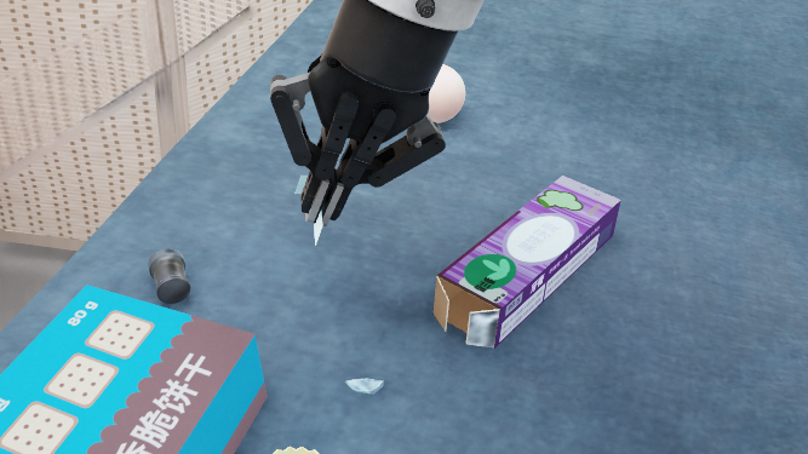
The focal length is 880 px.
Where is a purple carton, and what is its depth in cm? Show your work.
Location: (486, 308)
Edges: (497, 227), (555, 290)
Apparent size = sqrt((555 - 497)^2 + (290 - 227)^2) = 86 px
Physical size ≈ 6.7 cm
Distance from the camera = focal length * physical size / apparent size = 880 * 6.7 / 86 = 68.6 cm
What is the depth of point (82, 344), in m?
0.57
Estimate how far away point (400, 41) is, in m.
0.53
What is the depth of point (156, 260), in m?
0.68
